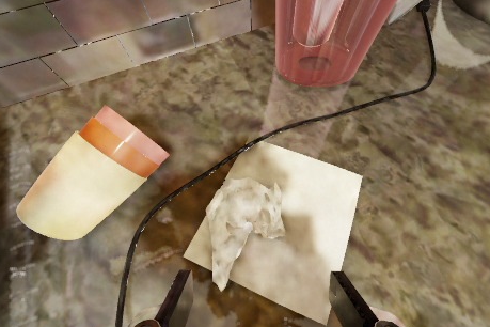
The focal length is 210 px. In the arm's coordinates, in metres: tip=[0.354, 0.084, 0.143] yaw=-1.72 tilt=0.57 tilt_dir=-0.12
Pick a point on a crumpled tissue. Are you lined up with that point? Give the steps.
Crumpled tissue: pixel (236, 205)
Where the gripper would land: (259, 269)
Gap right in the picture ≈ -0.021 m
Gap up in the picture ≈ 0.054 m
Picture right, in the arm's axes = (cos(yaw), sin(yaw)) = (cos(-1.72), sin(-1.72)) = (-0.149, -0.989)
Picture up, in the arm's axes = (-sin(yaw), cos(yaw)) = (0.989, -0.149)
Move = gap right * picture right + gap up * picture up = -0.021 * (-0.149, -0.989) + 0.054 * (0.989, -0.149) = (0.057, 0.013) m
New position = tip + move = (0.354, 0.084) + (0.057, 0.013) = (0.411, 0.097) m
Distance to move = sqrt(0.057^2 + 0.013^2) = 0.058 m
Lined up (within 0.02 m)? 0.058 >= 0.02, so no
